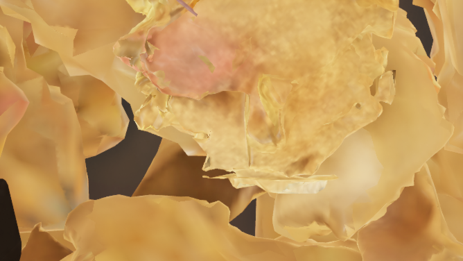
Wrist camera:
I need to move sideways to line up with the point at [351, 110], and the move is 0.014 meters right.
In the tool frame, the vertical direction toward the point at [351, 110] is down.
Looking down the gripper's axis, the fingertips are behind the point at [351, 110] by 0.077 meters.
